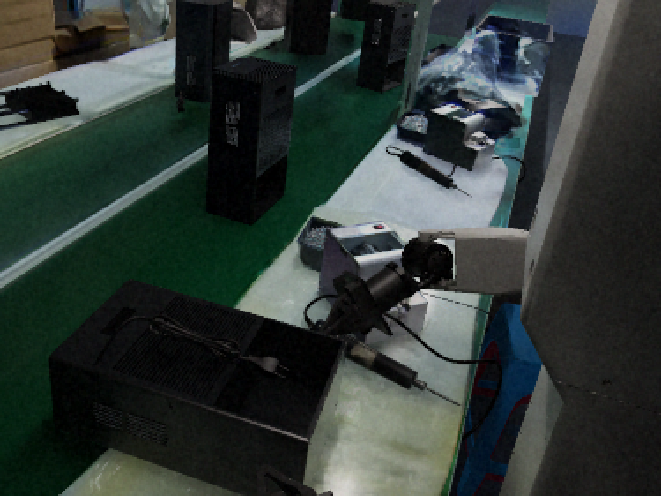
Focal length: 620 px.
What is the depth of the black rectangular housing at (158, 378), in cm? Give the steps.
Real size ≈ 37.2 cm
Endpoints: (56, 349), (331, 428)
Size in pixels = √((331 - 56)² + (428 - 349)²) = 286 px
Distance from the camera = focal length × real size / size in pixels = 620 × 37.2 / 286 = 80.6 cm
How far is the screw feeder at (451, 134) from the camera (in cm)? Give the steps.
Real size ≈ 21.0 cm
Endpoints: (426, 126), (493, 148)
Size in pixels = √((493 - 426)² + (148 - 126)²) = 71 px
Distance from the camera = focal length × real size / size in pixels = 620 × 21.0 / 71 = 183.4 cm
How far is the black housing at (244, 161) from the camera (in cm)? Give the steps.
Real size ≈ 39.5 cm
Endpoints: (239, 222), (255, 58)
Size in pixels = √((255 - 239)² + (222 - 58)²) = 165 px
Distance from the camera = focal length × real size / size in pixels = 620 × 39.5 / 165 = 148.4 cm
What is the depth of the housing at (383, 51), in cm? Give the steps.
Real size ≈ 37.3 cm
Endpoints: (377, 91), (392, 0)
Size in pixels = √((392 - 377)² + (91 - 0)²) = 92 px
Distance from the camera = focal length × real size / size in pixels = 620 × 37.3 / 92 = 251.4 cm
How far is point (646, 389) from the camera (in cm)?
55.1
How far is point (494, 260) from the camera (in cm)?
92.1
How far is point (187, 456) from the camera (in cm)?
78.3
